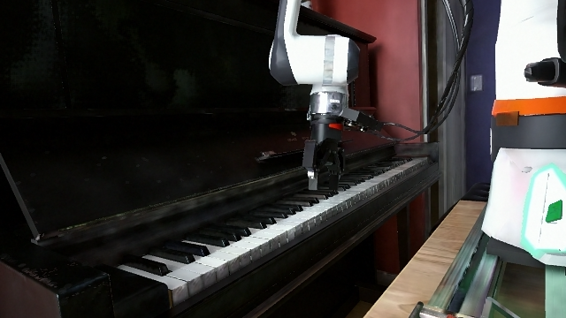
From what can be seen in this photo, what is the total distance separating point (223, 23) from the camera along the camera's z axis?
86.5cm

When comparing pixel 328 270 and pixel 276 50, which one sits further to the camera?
pixel 328 270

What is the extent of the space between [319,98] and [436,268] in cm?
43.3

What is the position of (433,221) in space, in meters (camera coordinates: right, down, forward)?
(1.021, 0.422, 2.270)

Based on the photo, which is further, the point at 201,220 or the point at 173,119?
the point at 173,119

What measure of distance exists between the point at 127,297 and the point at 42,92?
380 mm

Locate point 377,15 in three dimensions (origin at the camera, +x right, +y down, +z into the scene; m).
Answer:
(0.478, -0.729, 1.700)

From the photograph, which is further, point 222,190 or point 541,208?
point 222,190

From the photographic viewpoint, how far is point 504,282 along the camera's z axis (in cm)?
37.1

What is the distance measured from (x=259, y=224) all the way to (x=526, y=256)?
15.61 inches

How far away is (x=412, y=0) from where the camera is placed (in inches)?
62.75

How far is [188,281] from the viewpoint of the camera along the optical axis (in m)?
0.41

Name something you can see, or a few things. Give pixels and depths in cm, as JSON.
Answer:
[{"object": "black piano", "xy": [72, 163], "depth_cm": 51.4}]

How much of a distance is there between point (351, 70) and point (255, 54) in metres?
0.40

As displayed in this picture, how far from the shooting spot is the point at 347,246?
70.5 cm

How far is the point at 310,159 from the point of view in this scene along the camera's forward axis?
0.70 meters

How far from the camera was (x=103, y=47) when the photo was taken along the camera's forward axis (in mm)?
623

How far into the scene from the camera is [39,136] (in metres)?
0.50
